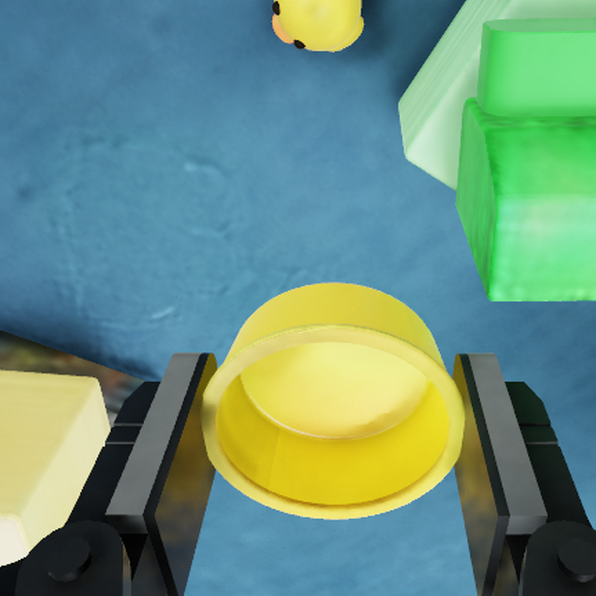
Relative to my fingertips, how far to the side is the green toy block at <537, 195>? Answer in millimetres. Answer in JSON. Use signs: + is right.
Answer:
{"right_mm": 46}
